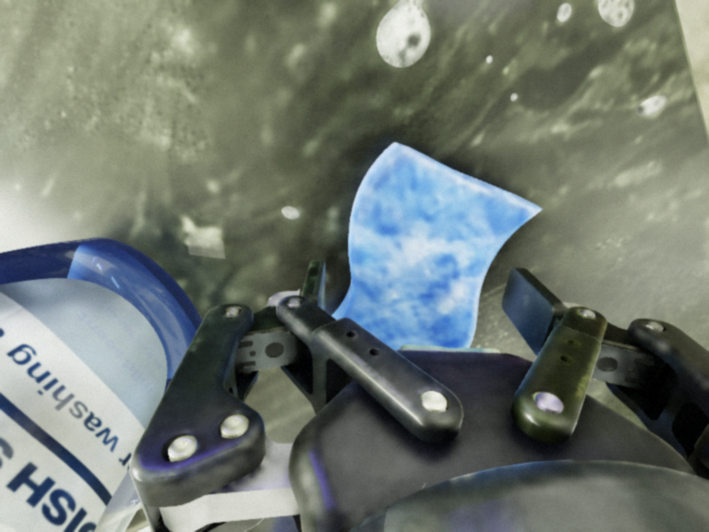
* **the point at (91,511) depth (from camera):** 107mm
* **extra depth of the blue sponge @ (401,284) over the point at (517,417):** 85mm
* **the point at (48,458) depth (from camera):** 101mm
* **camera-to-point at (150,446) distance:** 63mm
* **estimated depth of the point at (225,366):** 85mm
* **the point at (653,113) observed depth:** 145mm
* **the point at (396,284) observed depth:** 157mm
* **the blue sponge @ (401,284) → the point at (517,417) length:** 90mm
